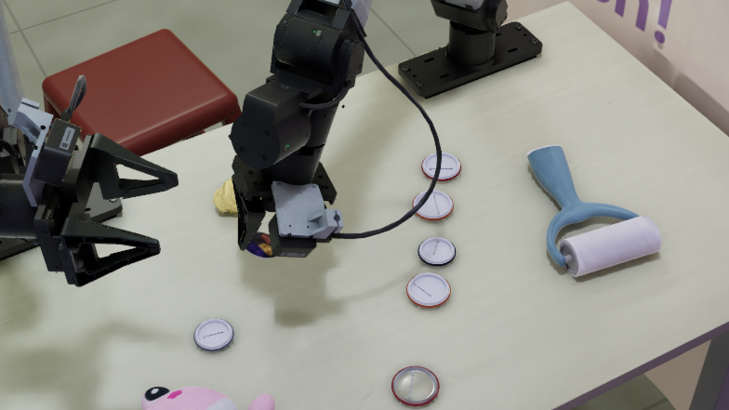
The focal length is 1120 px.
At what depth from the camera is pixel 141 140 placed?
6.229 feet

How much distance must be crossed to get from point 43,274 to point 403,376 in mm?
445

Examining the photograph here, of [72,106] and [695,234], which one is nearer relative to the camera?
[72,106]

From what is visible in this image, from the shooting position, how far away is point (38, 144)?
3.006 ft

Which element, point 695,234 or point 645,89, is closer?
point 695,234

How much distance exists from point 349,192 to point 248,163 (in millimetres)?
320

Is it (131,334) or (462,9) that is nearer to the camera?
(131,334)

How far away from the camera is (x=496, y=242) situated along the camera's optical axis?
52.38 inches

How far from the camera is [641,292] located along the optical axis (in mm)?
1272

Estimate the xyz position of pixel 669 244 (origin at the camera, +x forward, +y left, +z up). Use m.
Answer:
(1.322, -0.357, -0.046)

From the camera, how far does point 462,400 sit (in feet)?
3.853

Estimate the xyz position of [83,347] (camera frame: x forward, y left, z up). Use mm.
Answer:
(1234, 310, -157)

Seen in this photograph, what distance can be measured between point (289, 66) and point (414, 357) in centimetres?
34.0

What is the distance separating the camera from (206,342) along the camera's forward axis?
1.228m

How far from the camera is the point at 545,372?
1.197m

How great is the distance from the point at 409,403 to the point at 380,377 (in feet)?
0.159

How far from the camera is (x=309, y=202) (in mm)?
1153
